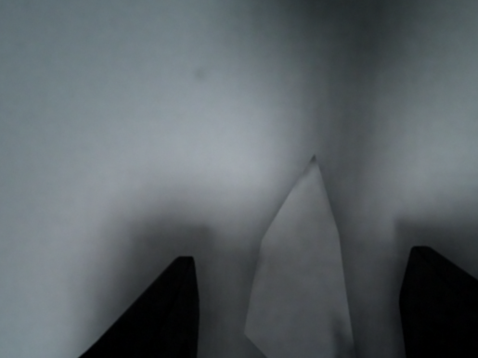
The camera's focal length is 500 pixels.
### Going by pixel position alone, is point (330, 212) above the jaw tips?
yes

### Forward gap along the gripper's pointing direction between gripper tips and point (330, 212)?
16 mm

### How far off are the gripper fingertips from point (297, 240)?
11 mm

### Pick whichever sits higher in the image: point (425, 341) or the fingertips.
the fingertips

